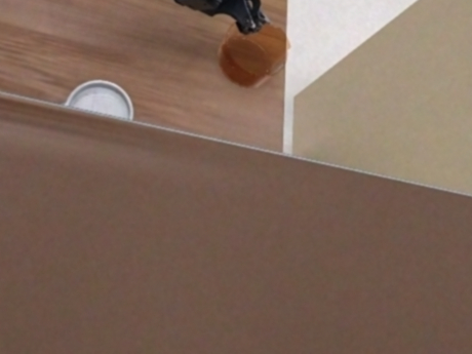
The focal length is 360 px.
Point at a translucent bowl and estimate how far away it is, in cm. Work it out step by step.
Location: (237, 51)
Opposite edges: (221, 42), (284, 66)
Apparent size = sqrt((284 - 221)^2 + (66 - 42)^2) = 67 px
Actual size ≈ 8.4 cm
Depth = focal length * actual size / apparent size = 360 * 8.4 / 67 = 45.1 cm
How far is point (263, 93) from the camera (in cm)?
47.9
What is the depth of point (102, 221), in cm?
27.8
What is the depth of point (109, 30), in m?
0.448
